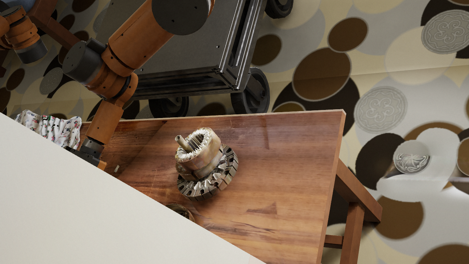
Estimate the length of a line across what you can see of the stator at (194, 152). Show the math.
Real span ~ 9.2 cm
Endpoints: (181, 166), (214, 132)
Apparent span = sqrt((214 - 181)**2 + (166 - 132)**2) = 47 px
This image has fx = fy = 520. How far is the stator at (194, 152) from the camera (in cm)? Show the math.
Distance from the camera = focal length * real span / apparent span = 520 * 9.2 / 47 = 101.8 cm
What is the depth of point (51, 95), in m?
2.436
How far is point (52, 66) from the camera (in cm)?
255.6
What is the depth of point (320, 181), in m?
0.956
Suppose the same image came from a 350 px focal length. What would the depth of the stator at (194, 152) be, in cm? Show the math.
Distance from the camera = focal length * real span / apparent span = 350 * 9.2 / 47 = 68.5 cm
